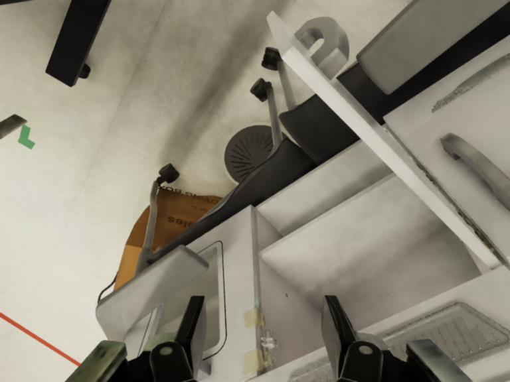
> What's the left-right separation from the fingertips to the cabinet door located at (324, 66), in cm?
Right by 4.0 centimeters.
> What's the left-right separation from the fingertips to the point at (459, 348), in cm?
Right by 14.1 centimeters.
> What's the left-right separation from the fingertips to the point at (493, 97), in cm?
Right by 26.6 centimeters.
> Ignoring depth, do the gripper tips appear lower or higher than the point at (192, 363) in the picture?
Higher.
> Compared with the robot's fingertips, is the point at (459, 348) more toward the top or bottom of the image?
Bottom.
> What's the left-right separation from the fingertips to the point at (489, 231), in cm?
Right by 19.3 centimeters.
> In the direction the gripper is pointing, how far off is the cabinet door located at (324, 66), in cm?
7.6 centimeters.
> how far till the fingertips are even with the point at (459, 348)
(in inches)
2.3 inches.
